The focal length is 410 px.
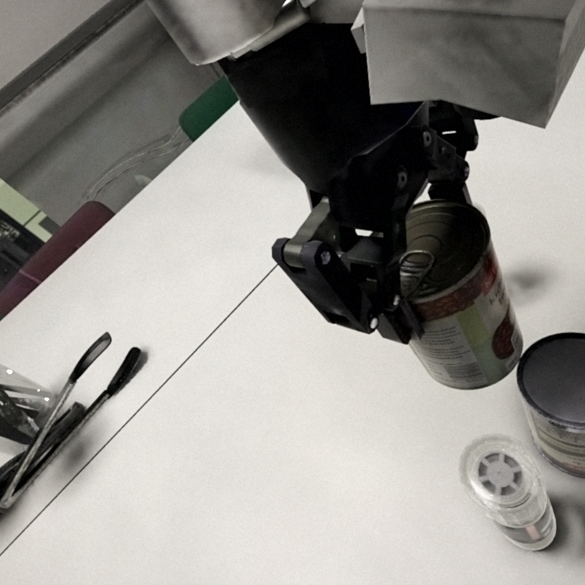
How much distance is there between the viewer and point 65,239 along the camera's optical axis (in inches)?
52.72

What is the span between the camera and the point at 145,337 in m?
0.774

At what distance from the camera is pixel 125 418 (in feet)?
2.182

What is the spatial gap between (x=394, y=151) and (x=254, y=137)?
3.191 feet

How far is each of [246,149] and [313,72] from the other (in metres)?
0.984

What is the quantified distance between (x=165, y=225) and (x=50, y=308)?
36.9 cm

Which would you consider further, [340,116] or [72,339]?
[72,339]

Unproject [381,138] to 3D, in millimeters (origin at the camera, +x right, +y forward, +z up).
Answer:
(32, 147, 56)

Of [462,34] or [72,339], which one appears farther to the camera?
[72,339]

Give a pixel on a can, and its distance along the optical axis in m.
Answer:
(462, 353), 0.247 m

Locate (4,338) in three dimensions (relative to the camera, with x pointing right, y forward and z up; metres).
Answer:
(-0.749, 1.100, -0.117)

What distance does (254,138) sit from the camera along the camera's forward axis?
1.074m

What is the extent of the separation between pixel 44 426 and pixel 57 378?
0.634ft

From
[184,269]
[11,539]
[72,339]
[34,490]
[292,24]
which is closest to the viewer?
[292,24]

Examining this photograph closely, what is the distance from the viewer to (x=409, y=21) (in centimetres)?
7.1

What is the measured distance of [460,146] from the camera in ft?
0.754

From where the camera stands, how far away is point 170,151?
199.9cm

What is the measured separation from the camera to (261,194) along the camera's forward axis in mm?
879
